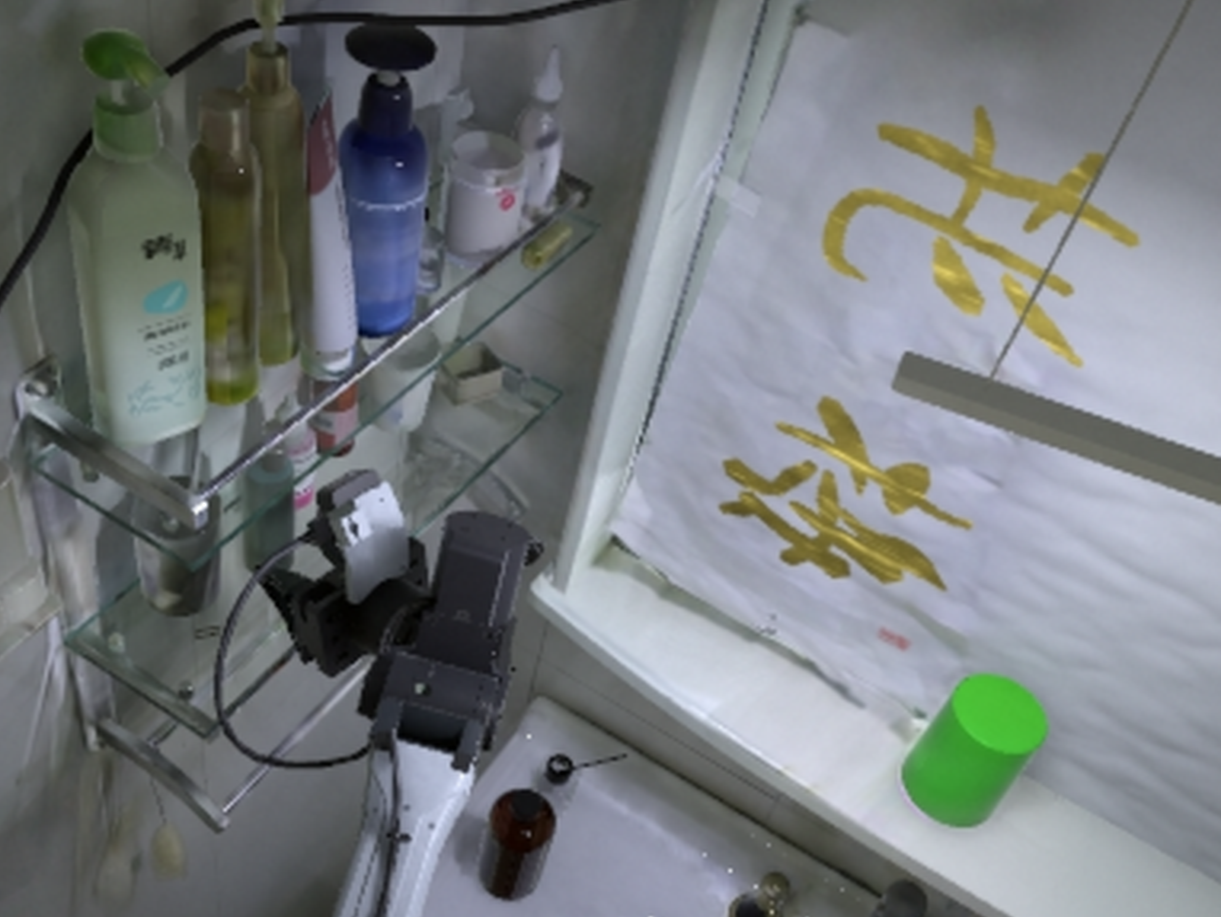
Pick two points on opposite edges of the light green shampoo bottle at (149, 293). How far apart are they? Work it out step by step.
True size ≈ 7.0 cm
Opposite edges: (79, 302), (200, 288)
Apparent size = √((200 - 79)² + (302 - 288)²) = 122 px
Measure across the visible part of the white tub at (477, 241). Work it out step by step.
True size ≈ 6.0 cm
Opposite edges: (441, 210), (520, 223)
Apparent size = √((520 - 441)² + (223 - 210)²) = 80 px
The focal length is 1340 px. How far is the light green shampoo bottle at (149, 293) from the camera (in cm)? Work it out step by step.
Distance = focal length × true size / apparent size = 1340 × 7.0 / 122 = 76.9 cm
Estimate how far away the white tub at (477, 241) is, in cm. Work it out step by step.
Distance = focal length × true size / apparent size = 1340 × 6.0 / 80 = 100.5 cm
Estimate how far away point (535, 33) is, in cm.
102.4
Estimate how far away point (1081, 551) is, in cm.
100.8
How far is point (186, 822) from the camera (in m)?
1.367
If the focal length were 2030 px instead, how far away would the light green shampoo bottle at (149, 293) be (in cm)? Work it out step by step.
Distance = focal length × true size / apparent size = 2030 × 7.0 / 122 = 116.5 cm
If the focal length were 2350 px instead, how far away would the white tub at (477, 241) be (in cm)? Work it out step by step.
Distance = focal length × true size / apparent size = 2350 × 6.0 / 80 = 176.2 cm
